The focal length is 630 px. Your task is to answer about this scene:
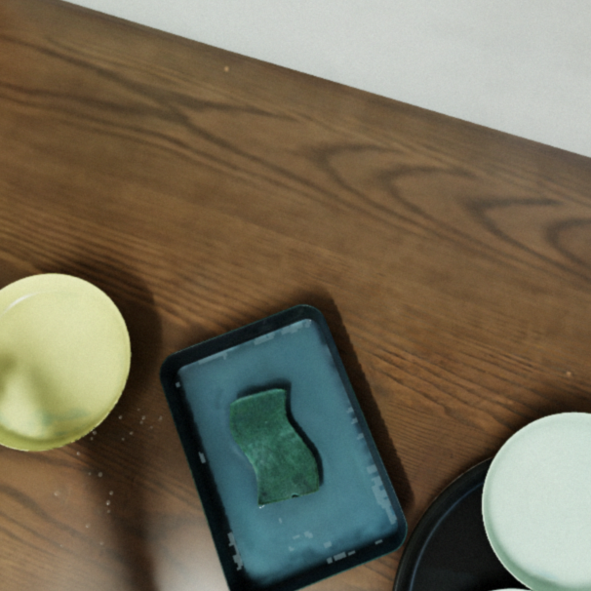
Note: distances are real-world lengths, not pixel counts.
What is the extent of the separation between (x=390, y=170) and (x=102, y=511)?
502 millimetres

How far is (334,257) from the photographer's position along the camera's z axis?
0.728 m

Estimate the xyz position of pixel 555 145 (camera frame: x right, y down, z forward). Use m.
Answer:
(0.307, -0.177, 0.742)

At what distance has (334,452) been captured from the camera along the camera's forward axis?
0.659 m

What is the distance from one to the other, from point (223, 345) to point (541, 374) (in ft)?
1.140

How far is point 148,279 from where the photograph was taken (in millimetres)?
739

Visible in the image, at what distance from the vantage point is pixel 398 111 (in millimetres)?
773

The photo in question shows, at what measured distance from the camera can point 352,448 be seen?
658 mm

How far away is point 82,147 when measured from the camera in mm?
793

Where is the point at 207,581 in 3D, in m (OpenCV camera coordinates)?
(-0.091, 0.296, 0.643)

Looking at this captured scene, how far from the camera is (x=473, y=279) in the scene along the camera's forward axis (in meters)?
0.708

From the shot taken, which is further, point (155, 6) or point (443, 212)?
point (155, 6)

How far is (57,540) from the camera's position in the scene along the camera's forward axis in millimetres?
667

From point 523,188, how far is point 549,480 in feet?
1.087

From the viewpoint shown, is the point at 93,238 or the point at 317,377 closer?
the point at 317,377

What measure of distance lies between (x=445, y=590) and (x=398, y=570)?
0.057 meters

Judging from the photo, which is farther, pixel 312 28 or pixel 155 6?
pixel 155 6
